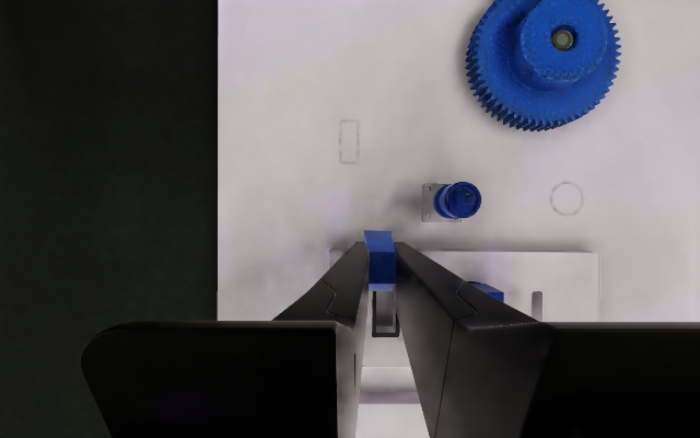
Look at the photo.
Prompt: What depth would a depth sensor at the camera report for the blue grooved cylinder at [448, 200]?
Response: 11.6 cm

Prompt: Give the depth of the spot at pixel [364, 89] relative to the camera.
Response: 14.1 cm

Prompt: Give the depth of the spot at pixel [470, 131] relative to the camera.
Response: 14.1 cm

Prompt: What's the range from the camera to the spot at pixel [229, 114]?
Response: 14.1 cm

